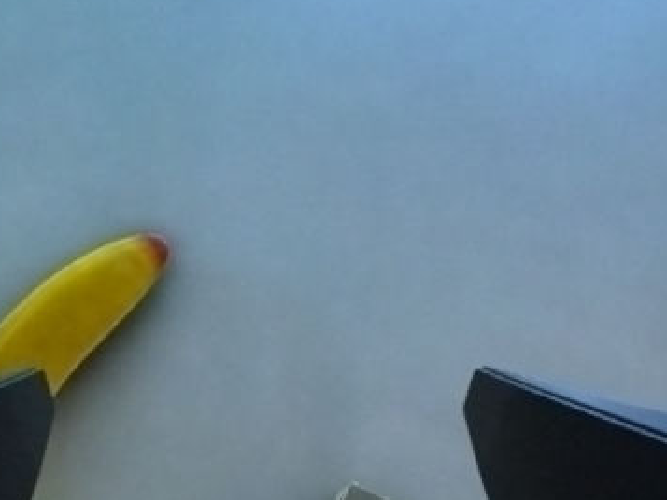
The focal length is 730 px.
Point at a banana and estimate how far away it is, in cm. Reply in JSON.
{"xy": [55, 344], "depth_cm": 28.3}
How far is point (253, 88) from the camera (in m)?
0.37
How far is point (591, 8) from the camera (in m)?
0.38
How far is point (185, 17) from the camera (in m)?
0.38
